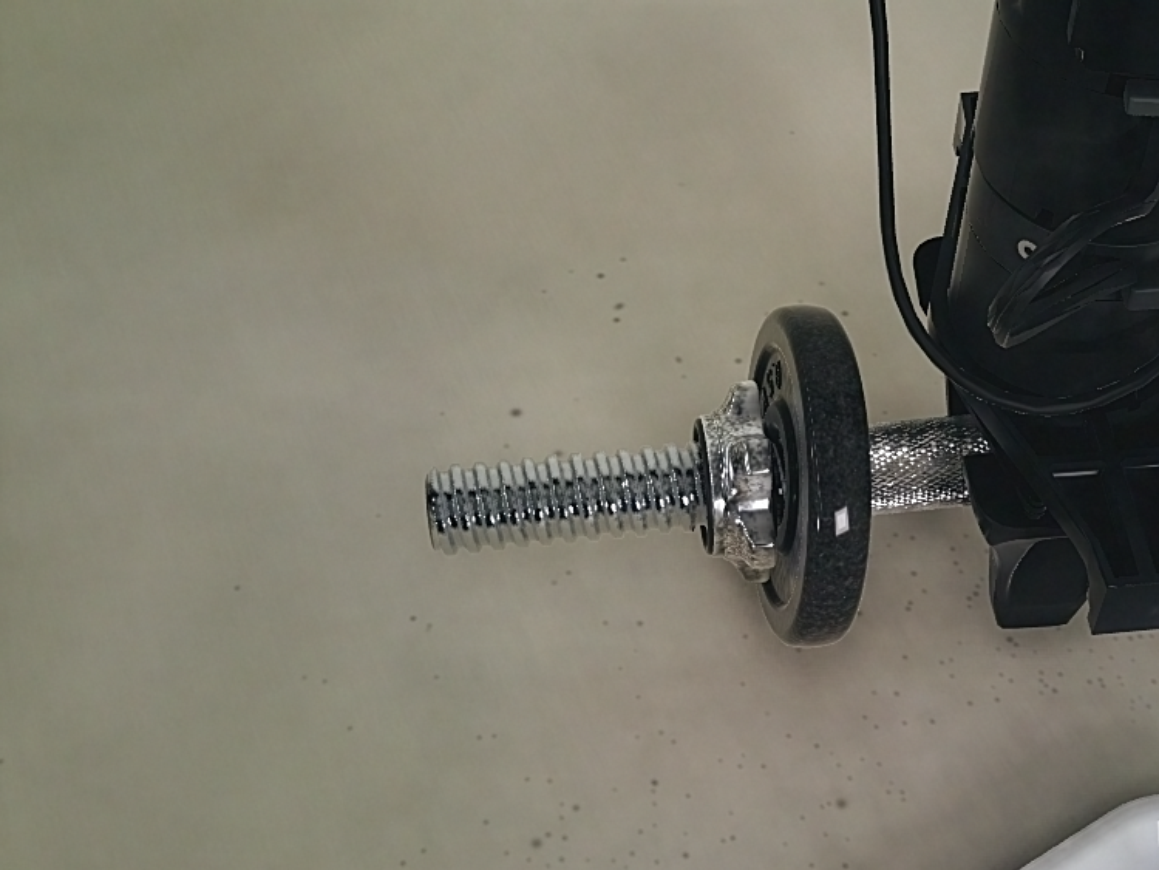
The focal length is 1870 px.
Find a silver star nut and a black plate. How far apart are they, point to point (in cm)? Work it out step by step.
Silver star nut: pixel (742, 425), depth ≈ 49.3 cm
Black plate: pixel (805, 373), depth ≈ 47.1 cm
Difference in the image plane ≈ 2.1 cm
Depth difference = 49.3 − 47.1 = 2.2 cm
Straight-line distance = √(difference in the image plane² + depth difference²) = √(2.1² + 2.2²) = 3.0 cm
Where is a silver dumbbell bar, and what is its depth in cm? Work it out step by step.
Position in the image: (482, 509)
Opposite edges: (562, 460), (570, 543)
Span in the image = √((570 − 562)² + (543 − 460)²) = 83 px
True span ≈ 2.2 cm
Distance from the camera = focal length × true span ÷ span in the image = 1870 × 2.2 ÷ 83 = 49.6 cm
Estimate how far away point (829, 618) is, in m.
0.48
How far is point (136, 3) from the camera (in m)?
0.71
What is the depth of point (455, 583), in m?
0.54
